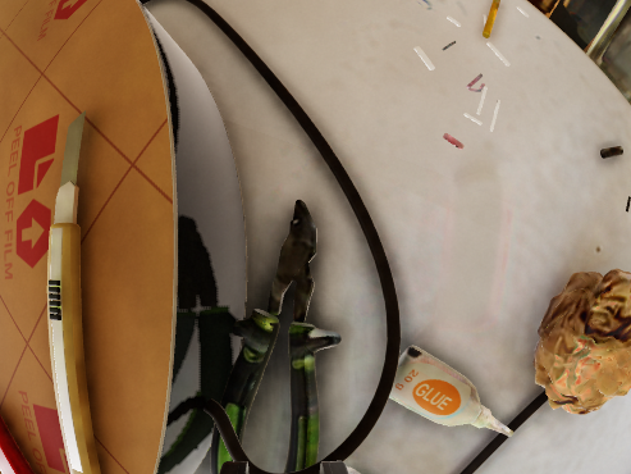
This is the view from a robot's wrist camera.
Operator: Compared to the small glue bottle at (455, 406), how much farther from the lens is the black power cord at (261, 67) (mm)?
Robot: approximately 40 millimetres
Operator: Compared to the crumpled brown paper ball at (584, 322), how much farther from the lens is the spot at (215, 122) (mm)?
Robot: approximately 55 millimetres
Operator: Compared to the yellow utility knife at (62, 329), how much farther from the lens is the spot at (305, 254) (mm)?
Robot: approximately 64 millimetres
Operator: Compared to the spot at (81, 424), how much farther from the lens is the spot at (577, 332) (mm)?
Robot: approximately 20 millimetres
